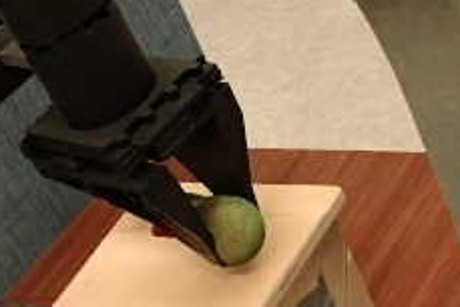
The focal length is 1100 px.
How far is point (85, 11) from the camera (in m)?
0.54
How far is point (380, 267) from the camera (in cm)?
74.9
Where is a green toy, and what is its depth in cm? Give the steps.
Position in the image: (240, 217)
Endpoints: (219, 194), (252, 258)
Span in the image = sqrt((252 - 219)^2 + (258 - 194)^2) = 72 px
Physical span: about 4.0 cm
Depth = focal length * physical span / span in the image = 1100 * 4.0 / 72 = 61.1 cm
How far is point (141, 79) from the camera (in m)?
0.58
